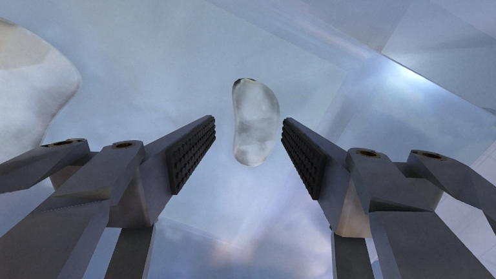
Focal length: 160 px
Aiming the tool tip at pixel <4, 44> without moving forward requires 198 mm to the left and 66 mm up.
To center pixel <19, 70> on the tool axis, the gripper moves 190 mm to the left and 47 mm up.
Along the gripper's pointing direction, pixel <4, 44> lies ahead of the fingertips by 13 mm.
For pointing at pixel <39, 74>, the required shift in the wrist image is up.
